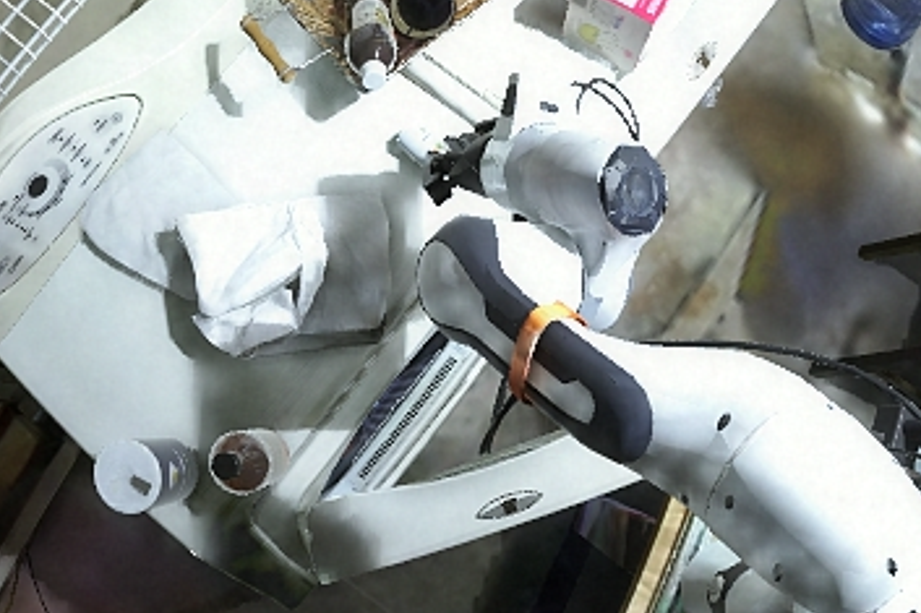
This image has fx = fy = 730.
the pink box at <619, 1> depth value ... 88 cm
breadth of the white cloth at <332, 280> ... 24 cm
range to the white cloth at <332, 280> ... 90 cm
